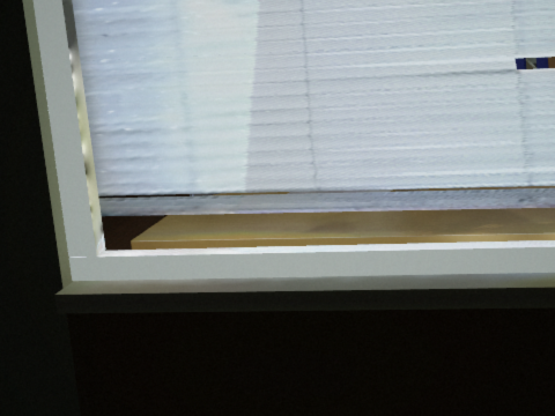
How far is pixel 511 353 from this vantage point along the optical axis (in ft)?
9.767

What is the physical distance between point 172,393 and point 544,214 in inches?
24.63

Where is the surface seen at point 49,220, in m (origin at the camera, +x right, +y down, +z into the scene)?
(-0.344, 0.018, 3.165)

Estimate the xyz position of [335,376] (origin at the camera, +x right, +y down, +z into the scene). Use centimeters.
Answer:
(8.6, 24.7, 307.6)

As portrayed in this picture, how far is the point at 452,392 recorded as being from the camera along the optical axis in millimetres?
3022

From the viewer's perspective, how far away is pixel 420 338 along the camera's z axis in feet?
9.898

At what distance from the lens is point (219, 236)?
327.5cm

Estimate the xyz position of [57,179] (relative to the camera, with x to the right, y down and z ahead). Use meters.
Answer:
(-0.334, -0.043, 3.179)

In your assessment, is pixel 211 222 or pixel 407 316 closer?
pixel 407 316

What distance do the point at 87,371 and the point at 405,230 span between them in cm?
53.2

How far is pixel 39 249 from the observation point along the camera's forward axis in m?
3.183

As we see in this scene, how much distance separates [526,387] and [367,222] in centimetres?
42.0

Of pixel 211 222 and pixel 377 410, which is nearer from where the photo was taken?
pixel 377 410

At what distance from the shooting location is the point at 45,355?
322.8 cm

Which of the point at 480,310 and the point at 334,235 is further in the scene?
the point at 334,235

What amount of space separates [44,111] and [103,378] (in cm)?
41.8

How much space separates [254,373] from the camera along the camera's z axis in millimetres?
3118

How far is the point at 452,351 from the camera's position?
300.6 centimetres

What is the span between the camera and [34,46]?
10.228 ft

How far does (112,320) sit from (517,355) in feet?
2.047

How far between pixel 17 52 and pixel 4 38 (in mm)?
29
